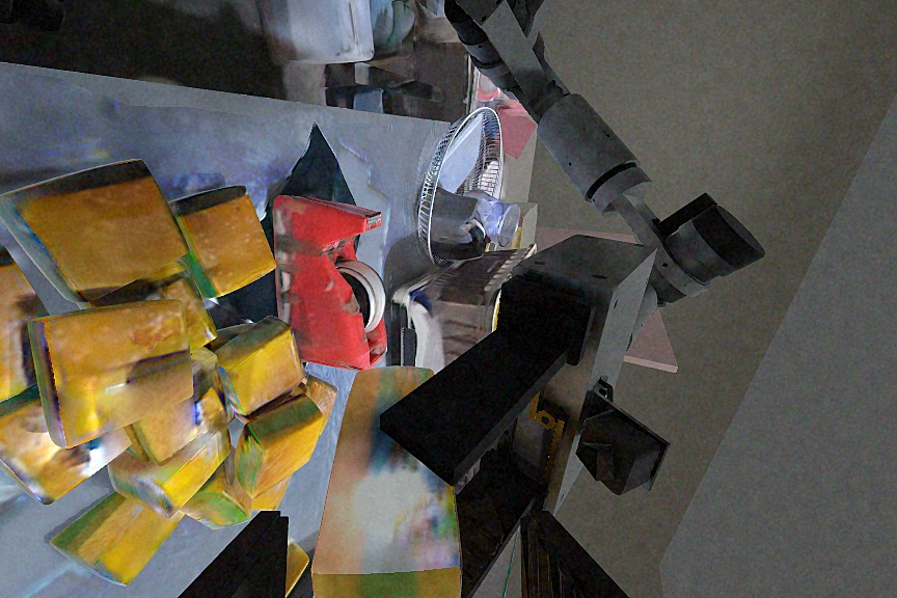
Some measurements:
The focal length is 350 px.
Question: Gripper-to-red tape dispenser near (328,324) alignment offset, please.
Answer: Lining the jaws up with the red tape dispenser near (328,324) requires a translation of 8.9 cm to the left and 9.2 cm up.

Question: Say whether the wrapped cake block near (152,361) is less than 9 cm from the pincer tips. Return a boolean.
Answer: false

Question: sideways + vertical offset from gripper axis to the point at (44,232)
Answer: The alignment correction needed for the point at (44,232) in the gripper's frame is 20.9 cm to the left and 13.2 cm up.

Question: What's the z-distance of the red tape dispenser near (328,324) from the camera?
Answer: The range from the camera to the red tape dispenser near (328,324) is 39.8 cm.

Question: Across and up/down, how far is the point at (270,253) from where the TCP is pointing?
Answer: To point right at the point at (270,253), I need to shift 13.5 cm to the left and 15.7 cm up.

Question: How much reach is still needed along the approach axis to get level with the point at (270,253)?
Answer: Moving straight along its axis, the tool tip reaches the level of the point at (270,253) after 21.7 cm.

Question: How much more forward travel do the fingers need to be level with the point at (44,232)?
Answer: The point at (44,232) lies ahead of the gripper tips, along the gripper axis, by 7.6 cm.

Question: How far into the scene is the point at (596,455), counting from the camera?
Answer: The z-distance from the camera to the point at (596,455) is 14.6 cm.

